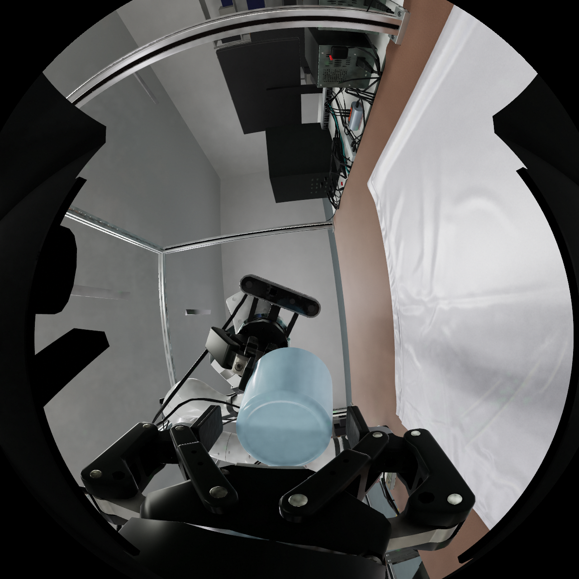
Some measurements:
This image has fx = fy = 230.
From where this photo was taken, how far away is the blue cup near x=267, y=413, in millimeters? Approximately 116 millimeters
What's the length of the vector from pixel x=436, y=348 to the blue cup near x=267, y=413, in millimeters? Approximately 380 millimeters
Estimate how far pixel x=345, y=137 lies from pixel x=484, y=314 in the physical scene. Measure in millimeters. Approximately 782 millimeters
